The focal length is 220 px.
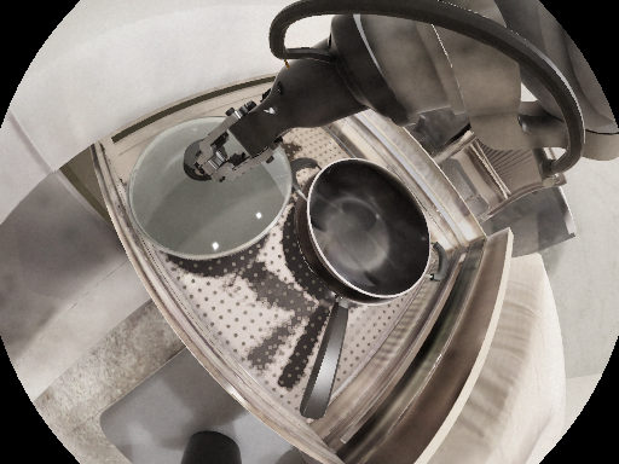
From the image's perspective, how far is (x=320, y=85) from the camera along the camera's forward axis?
0.095 meters

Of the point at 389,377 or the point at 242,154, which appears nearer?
the point at 242,154

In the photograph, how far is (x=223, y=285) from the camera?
0.912ft

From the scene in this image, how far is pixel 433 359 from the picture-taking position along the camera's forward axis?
0.198 meters

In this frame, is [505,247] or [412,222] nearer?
[505,247]

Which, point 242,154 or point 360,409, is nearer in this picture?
point 242,154

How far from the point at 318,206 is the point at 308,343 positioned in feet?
0.690

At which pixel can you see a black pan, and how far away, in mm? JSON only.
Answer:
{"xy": [370, 208], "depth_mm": 405}

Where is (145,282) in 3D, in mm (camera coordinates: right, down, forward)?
(-122, 37, 134)

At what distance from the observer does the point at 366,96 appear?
8.3 centimetres

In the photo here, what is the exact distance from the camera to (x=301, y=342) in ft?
0.935

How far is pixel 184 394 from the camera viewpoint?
1.128 ft

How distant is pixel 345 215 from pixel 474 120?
0.997 ft

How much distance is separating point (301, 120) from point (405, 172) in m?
0.310

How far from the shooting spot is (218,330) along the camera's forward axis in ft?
0.835

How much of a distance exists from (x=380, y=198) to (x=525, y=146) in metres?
0.336

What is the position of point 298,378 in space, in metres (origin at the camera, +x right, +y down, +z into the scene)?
(-0.016, 0.202, 0.263)

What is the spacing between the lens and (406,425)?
15.4 cm
